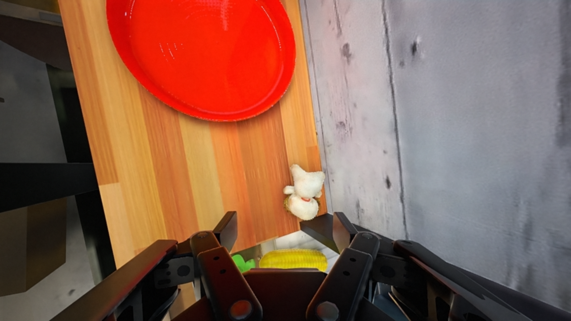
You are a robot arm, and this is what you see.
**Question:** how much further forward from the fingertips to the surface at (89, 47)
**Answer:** 3.7cm

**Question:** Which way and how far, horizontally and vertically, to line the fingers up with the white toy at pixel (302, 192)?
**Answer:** 2.0cm to the right and 0.2cm up

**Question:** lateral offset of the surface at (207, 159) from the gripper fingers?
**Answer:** 8.9cm to the left

